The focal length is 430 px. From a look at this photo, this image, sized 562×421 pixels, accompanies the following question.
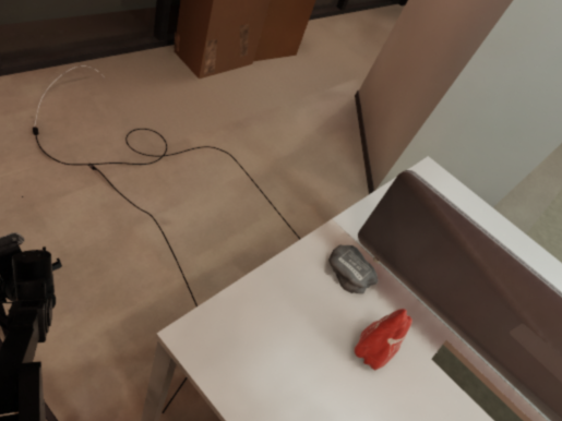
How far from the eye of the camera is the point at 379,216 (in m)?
1.314

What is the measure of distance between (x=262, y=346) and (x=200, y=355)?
15.9 cm

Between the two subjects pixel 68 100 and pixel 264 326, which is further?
pixel 68 100

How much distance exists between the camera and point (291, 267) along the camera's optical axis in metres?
1.274

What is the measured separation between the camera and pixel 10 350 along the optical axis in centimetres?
56.9

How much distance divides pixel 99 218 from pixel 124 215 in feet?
0.381

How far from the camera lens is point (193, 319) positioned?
1.073 metres

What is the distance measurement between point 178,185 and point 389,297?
4.667 ft

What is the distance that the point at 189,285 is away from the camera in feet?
6.474

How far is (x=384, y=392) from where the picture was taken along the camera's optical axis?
3.607 feet

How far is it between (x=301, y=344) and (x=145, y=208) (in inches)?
52.95

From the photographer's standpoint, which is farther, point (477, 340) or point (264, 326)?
point (477, 340)

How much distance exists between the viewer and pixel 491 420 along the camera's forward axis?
3.738 feet

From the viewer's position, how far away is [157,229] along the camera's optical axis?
83.62 inches

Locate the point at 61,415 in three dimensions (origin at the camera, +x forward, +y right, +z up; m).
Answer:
(1.482, -0.768, -0.716)

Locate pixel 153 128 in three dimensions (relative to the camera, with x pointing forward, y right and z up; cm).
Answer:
(259.6, -76.0, 48.8)

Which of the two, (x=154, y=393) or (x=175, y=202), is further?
(x=175, y=202)
